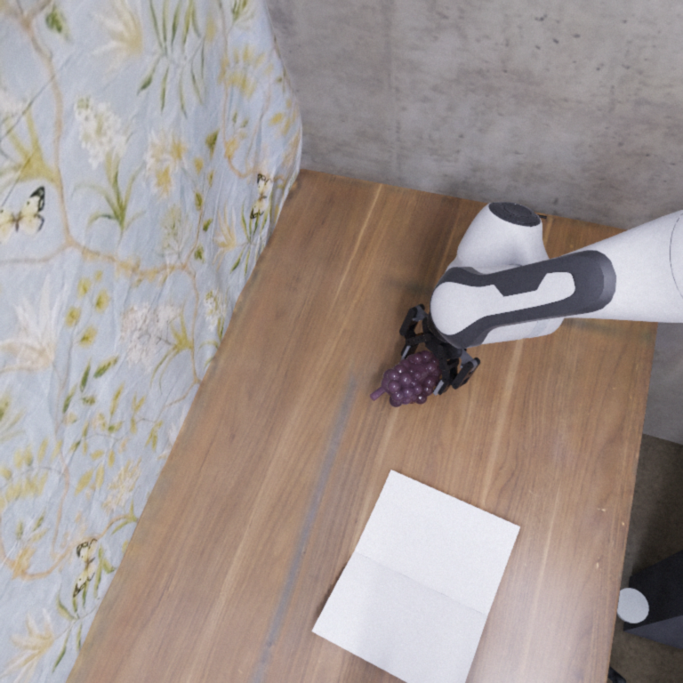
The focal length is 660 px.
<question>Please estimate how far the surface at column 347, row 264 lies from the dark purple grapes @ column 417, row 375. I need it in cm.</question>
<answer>33.0 centimeters</answer>
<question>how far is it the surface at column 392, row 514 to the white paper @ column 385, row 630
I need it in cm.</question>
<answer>17.5 centimeters</answer>
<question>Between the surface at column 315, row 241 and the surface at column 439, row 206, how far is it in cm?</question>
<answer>25.9 centimeters</answer>
